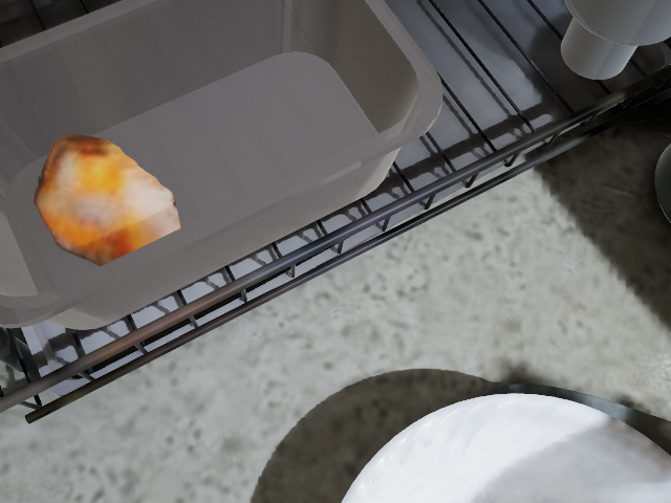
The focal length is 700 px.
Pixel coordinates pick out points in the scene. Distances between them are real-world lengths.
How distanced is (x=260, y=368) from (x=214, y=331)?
0.033 meters

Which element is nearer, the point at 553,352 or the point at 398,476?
the point at 398,476

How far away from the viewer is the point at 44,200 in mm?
336

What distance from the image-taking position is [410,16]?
42.1cm

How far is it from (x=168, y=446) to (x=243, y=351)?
6.1cm

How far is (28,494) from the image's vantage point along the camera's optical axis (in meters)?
0.344

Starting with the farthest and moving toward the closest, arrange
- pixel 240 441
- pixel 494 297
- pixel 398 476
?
pixel 494 297 → pixel 240 441 → pixel 398 476

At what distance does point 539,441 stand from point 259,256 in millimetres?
162

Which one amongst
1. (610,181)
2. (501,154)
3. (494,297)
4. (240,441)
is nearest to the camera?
(501,154)

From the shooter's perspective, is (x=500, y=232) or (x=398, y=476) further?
(x=500, y=232)

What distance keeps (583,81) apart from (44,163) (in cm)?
30.0

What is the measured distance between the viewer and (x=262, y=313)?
0.383 metres

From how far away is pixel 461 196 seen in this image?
360 mm

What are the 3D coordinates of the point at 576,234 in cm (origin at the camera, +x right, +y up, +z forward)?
(14.0, 1.0, 40.6)

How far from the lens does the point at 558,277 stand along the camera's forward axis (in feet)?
1.296

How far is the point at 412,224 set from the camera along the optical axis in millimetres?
353

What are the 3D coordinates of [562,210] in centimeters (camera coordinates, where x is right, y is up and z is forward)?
(13.4, 2.5, 41.2)

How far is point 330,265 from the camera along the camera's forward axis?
13.50 inches

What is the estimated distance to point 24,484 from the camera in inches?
13.61

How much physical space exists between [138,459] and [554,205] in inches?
10.69

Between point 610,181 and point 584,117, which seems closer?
point 584,117

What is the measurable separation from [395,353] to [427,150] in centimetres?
11.2

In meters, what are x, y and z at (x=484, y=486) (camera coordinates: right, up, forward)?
(0.071, -0.113, 0.332)
